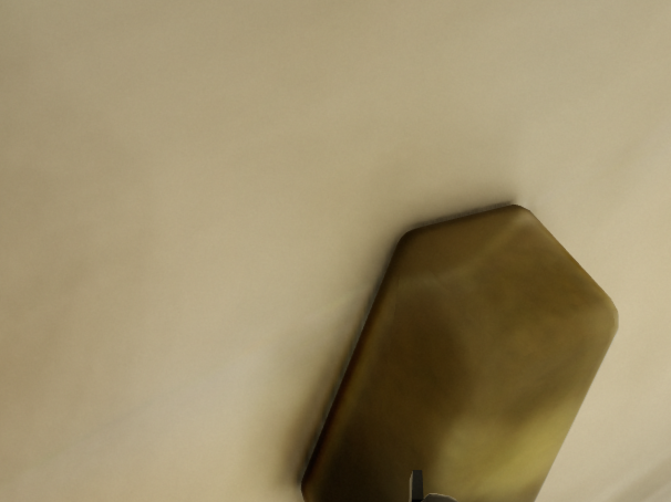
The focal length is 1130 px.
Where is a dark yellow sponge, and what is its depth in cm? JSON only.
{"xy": [475, 313], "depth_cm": 21.2}
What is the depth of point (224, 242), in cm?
19.9
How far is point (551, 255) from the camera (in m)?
0.231
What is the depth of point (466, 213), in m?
0.240
